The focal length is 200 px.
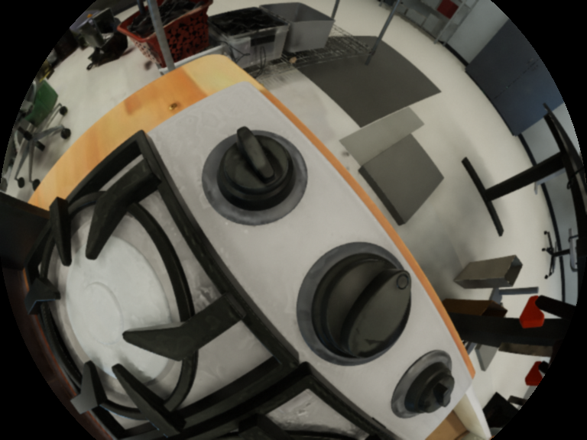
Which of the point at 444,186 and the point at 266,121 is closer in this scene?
the point at 266,121

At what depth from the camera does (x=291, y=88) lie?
87.2 centimetres

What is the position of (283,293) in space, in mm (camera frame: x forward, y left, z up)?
(83, 4, -31)

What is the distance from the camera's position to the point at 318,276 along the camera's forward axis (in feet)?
0.272

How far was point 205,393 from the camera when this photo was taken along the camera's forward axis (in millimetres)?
64

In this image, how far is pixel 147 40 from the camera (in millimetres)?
332

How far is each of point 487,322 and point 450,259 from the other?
1.749ft

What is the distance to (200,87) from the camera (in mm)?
122

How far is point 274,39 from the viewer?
2.031 ft

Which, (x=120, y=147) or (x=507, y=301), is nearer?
(x=120, y=147)

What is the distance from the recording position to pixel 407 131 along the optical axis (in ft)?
3.020

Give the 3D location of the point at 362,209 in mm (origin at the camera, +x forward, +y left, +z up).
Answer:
(98, -35, 5)

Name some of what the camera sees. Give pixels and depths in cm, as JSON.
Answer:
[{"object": "stove knob", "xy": [256, 162], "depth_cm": 7.3}]

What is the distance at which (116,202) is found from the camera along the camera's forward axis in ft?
0.201

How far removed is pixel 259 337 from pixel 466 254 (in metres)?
1.202

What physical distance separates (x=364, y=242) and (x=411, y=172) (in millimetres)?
885

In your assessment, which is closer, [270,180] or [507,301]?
[270,180]

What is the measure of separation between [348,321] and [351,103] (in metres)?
1.083
